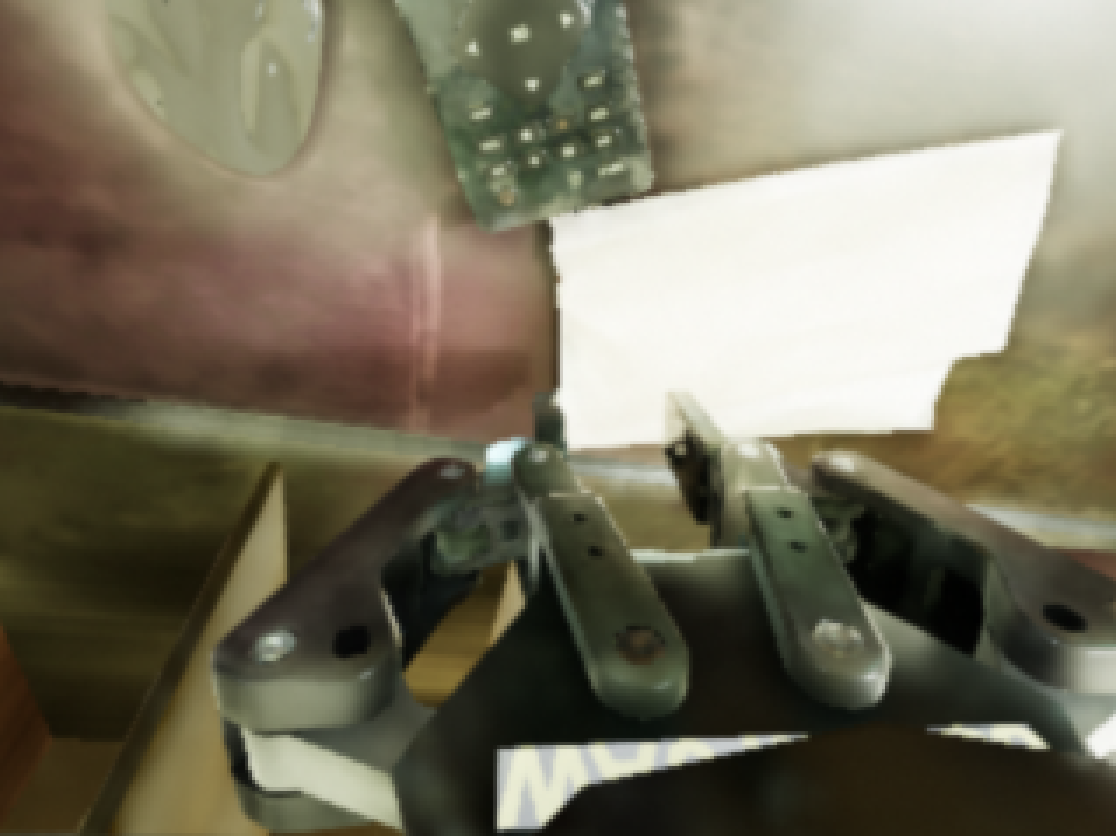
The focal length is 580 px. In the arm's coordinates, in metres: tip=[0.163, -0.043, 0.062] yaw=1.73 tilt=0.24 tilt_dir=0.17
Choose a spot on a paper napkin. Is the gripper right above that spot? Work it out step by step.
Paper napkin: at (928, 267)
Spot straight below the gripper: (590, 333)
Error right in the image ≈ 0.122 m
Error up in the image ≈ 0.027 m
Image right, in the arm's axes = (cos(yaw), sin(yaw)) = (cos(1.73), sin(1.73)) = (-0.159, 0.987)
Image up, in the arm's axes = (-sin(yaw), cos(yaw)) = (-0.987, -0.159)
Move = error right × image right + error up × image up = 0.122 × (-0.159, 0.987) + 0.027 × (-0.987, -0.159) = (-0.046, 0.116) m
New position = tip + move = (0.163, -0.043) + (-0.046, 0.116) = (0.117, 0.073) m
Length of the move = √((-0.046)² + 0.116²) = 0.125 m
Lined up (within 0.02 m)? 0.125 ≥ 0.02, so no
